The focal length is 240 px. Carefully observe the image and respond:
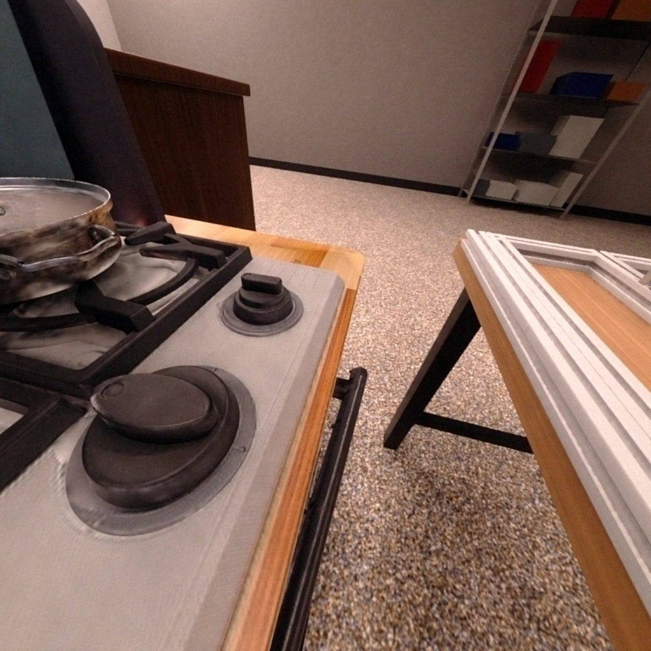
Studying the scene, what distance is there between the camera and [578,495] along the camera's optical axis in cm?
10.7

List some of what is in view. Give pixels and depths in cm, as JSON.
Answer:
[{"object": "stove knob", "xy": [193, 427], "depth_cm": 7.2}]

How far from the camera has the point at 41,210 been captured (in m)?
0.149

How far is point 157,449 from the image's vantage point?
0.074 m

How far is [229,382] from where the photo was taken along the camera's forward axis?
0.346ft

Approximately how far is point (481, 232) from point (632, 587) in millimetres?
289

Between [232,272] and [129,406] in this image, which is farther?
[232,272]

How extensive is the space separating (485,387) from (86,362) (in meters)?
0.967

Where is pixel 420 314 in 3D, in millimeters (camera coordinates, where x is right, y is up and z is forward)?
(427, 50, 1086)

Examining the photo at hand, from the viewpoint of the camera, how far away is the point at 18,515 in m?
0.069

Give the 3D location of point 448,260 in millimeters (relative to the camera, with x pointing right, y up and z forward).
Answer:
(790, 414, 1552)

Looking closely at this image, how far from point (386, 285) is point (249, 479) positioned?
1.247 metres

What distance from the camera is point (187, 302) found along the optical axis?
0.439ft

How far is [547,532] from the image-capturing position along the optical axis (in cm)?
52.4

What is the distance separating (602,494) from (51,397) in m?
0.208

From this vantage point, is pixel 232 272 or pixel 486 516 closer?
pixel 232 272

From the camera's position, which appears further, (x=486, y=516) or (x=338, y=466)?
(x=486, y=516)

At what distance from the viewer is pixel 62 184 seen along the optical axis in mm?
145
